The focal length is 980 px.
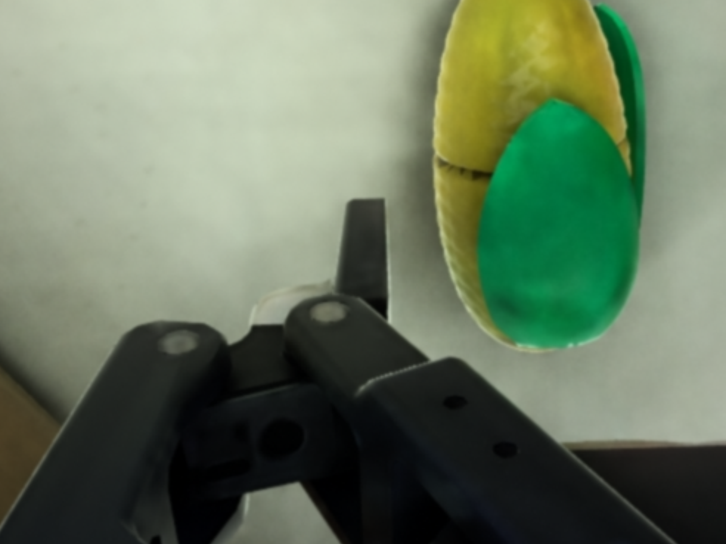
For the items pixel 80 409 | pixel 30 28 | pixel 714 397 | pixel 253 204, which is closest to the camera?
pixel 80 409

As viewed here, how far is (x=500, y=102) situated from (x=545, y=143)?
1.2 cm

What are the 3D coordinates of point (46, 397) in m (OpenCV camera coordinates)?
(-0.070, 0.028, 0.222)

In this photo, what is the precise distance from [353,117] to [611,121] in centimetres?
5.6

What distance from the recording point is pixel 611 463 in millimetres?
102

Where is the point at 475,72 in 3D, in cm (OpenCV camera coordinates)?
(2.0, -3.6, 17.6)

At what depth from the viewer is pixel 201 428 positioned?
11.8 cm

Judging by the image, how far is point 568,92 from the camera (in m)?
0.17

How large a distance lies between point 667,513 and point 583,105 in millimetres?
97

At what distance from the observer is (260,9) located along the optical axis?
196mm

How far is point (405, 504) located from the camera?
0.345 ft

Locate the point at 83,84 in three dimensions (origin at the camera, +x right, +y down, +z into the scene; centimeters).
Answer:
(-5.5, -3.7, 19.6)

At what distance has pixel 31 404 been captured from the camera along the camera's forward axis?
21.0cm

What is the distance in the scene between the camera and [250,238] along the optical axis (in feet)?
0.70

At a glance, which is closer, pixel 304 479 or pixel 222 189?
pixel 304 479

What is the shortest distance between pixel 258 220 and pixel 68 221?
3.9 cm

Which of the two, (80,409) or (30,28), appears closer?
(80,409)

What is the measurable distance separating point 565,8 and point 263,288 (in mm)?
90

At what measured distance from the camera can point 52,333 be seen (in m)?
0.22

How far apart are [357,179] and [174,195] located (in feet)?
0.13

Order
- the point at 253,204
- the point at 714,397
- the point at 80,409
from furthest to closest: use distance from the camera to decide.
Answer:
the point at 714,397
the point at 253,204
the point at 80,409

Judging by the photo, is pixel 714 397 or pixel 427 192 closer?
pixel 427 192

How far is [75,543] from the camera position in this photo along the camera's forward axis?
0.09m
